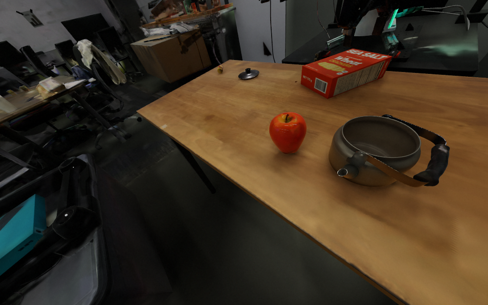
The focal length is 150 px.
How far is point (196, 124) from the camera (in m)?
0.486
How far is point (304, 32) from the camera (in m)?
1.721
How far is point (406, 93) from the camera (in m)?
0.392
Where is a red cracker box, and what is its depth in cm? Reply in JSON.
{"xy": [350, 76], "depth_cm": 41.2}
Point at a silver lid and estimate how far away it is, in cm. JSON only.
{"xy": [248, 75], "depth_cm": 64.7}
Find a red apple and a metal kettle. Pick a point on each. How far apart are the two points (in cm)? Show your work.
Red apple: pixel (289, 126), depth ≈ 26.9 cm
Metal kettle: pixel (396, 147), depth ≈ 26.4 cm
Gap across the image ≈ 19.4 cm
Depth gap = 26.9 − 26.4 = 0.5 cm
Total distance = √(gap across the image² + depth gap²) = √(19.4² + 0.5²) = 19.4 cm
